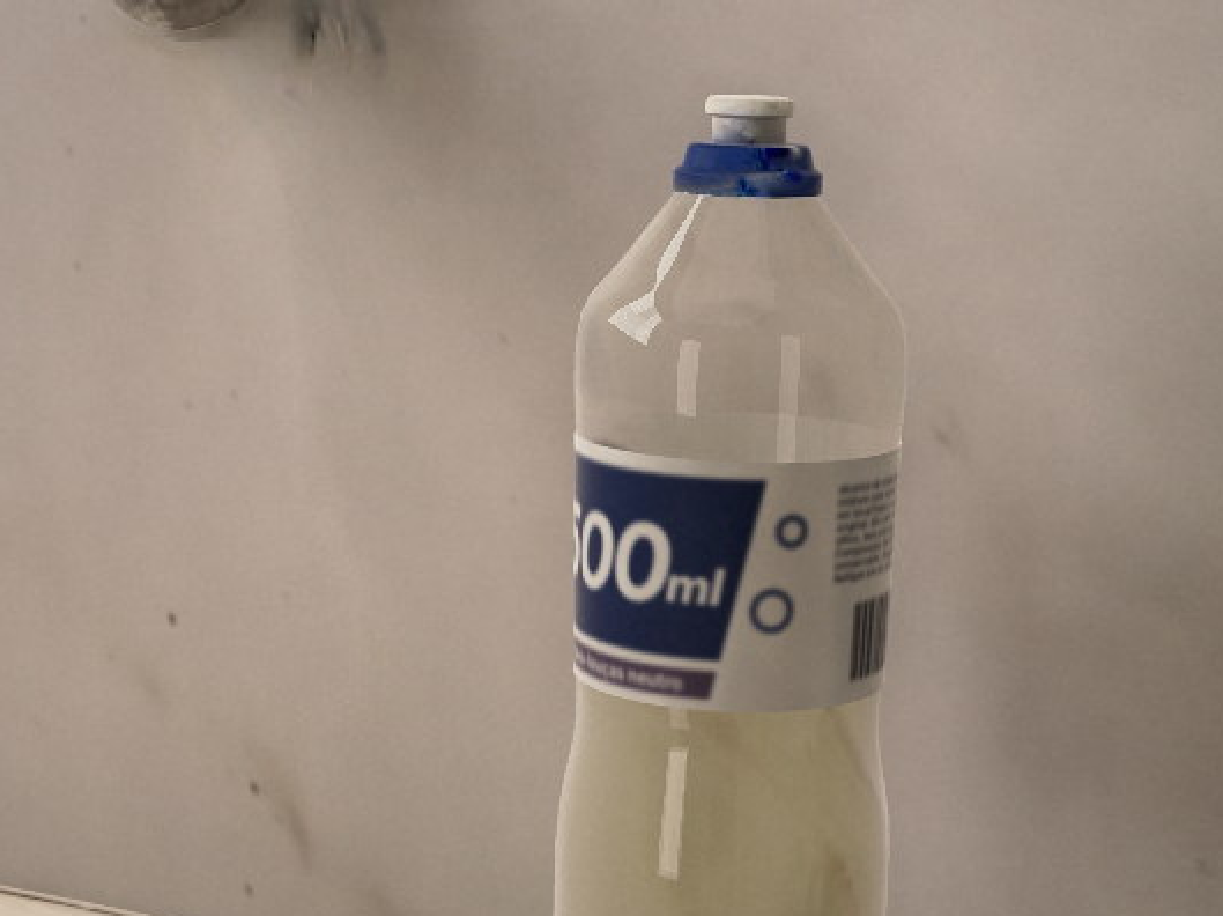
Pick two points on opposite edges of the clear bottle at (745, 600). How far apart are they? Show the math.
Physical span ≈ 5.6 cm
Edges: (573, 594), (889, 605)
Span in pixels = √((889 − 573)² + (605 − 594)²) = 316 px
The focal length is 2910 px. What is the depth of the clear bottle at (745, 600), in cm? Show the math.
Distance from the camera = focal length × physical span ÷ span in pixels = 2910 × 5.6 ÷ 316 = 51.6 cm
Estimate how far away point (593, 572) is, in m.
0.511
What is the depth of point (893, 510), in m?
0.513
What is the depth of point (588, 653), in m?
0.515
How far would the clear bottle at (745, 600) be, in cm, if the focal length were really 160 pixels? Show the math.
Distance from the camera = focal length × physical span ÷ span in pixels = 160 × 5.6 ÷ 316 = 2.8 cm
